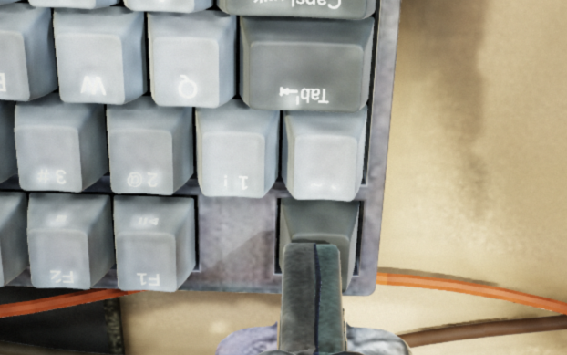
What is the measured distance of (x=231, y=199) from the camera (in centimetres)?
18.7

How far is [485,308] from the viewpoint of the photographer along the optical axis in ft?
0.763

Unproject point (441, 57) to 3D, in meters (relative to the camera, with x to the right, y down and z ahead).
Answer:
(0.038, -0.029, 0.196)

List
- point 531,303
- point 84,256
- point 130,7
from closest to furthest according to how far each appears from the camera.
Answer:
point 130,7
point 84,256
point 531,303

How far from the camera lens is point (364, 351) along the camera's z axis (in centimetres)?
14.9

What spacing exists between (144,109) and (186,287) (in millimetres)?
47

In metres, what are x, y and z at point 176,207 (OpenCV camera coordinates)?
(-0.024, 0.007, 0.184)

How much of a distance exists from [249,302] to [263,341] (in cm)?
8.3

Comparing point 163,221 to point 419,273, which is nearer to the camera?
point 163,221

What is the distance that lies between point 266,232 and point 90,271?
1.59 inches

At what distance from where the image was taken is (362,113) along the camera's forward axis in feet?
0.571

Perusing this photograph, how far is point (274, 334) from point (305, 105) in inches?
1.84

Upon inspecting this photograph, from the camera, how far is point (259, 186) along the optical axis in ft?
0.564

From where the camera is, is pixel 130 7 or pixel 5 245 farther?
pixel 5 245

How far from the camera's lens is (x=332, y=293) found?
6.31 inches

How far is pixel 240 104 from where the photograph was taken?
17.6cm

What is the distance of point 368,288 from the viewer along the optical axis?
19.6 centimetres
